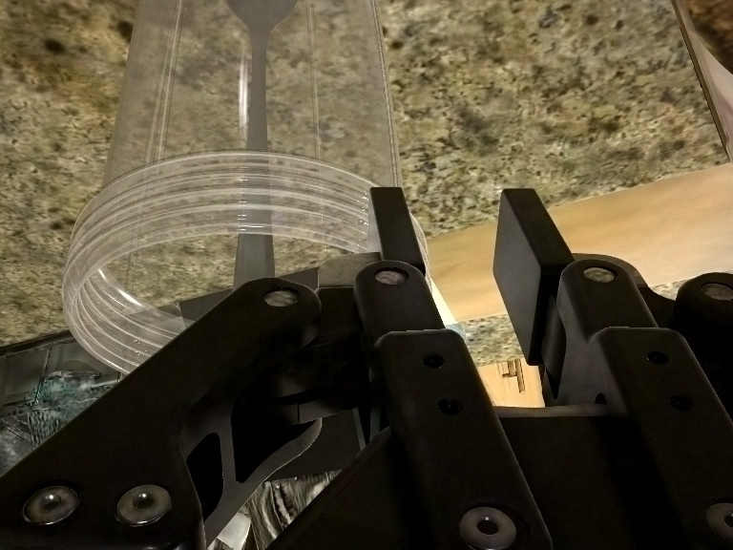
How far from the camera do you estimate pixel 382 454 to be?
9.6cm

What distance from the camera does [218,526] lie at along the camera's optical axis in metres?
0.113

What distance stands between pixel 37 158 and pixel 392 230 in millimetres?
346

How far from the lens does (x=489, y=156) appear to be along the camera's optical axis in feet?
1.482

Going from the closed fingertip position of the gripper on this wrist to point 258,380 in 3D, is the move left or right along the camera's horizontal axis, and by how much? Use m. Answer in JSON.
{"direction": "left", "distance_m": 0.035}

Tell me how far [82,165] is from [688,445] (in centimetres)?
41.3

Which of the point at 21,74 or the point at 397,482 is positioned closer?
the point at 397,482

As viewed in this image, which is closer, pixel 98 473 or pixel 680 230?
pixel 98 473

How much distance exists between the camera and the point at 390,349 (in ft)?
0.338

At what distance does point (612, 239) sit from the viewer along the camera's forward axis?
69.5 cm

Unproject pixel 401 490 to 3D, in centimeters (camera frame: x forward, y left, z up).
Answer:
(9.1, -0.4, -2.5)

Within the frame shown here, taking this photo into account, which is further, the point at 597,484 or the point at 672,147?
the point at 672,147

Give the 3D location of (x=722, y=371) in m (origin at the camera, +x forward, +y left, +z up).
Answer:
(0.128, -0.058, -0.016)

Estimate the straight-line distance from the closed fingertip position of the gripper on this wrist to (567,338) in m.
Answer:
0.054

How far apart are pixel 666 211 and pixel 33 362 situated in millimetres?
618

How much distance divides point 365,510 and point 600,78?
1.183 feet

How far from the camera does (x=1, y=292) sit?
1.820ft

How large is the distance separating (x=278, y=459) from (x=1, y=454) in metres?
0.835

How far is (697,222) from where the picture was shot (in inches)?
26.73

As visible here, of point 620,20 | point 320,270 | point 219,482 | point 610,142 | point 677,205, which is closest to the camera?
point 219,482

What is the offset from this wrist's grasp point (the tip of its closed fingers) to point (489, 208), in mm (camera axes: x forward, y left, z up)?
(321, -59, 31)

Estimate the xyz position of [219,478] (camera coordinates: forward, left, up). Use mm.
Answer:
(111, 21, -29)

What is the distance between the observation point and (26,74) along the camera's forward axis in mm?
383

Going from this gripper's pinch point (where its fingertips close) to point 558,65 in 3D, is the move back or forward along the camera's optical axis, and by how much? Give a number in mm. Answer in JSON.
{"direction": "forward", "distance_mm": 219}

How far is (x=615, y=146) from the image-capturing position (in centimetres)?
45.0

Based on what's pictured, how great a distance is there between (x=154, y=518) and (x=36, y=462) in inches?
0.68

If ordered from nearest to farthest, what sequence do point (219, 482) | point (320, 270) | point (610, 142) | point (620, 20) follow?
point (219, 482) < point (320, 270) < point (620, 20) < point (610, 142)
